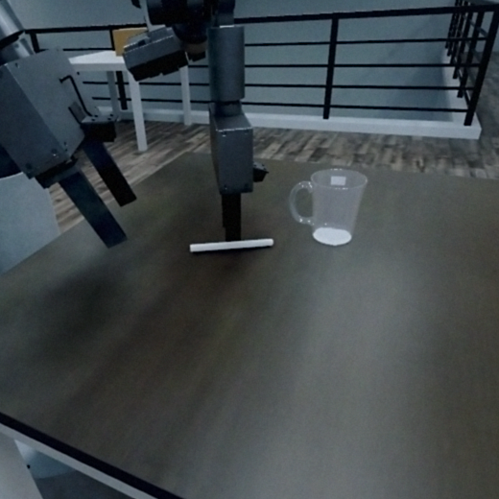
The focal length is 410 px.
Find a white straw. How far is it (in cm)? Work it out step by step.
Pixel: (249, 244)
Opposite edges: (190, 248), (273, 242)
Size in pixels = sqrt((273 - 190)^2 + (248 - 242)^2) = 83 px
Actual size: about 13.5 cm
Depth = focal length * actual size / size in pixels = 410 * 13.5 / 83 = 66.7 cm
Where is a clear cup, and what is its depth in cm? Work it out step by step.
Pixel: (340, 206)
Opposite edges: (314, 238), (333, 168)
Size in pixels = sqrt((333 - 314)^2 + (238 - 168)^2) = 73 px
Actual size: about 11.8 cm
Depth = focal length * actual size / size in pixels = 410 * 11.8 / 73 = 66.3 cm
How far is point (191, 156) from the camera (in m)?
1.083
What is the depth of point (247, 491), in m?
0.334
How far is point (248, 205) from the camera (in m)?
0.803
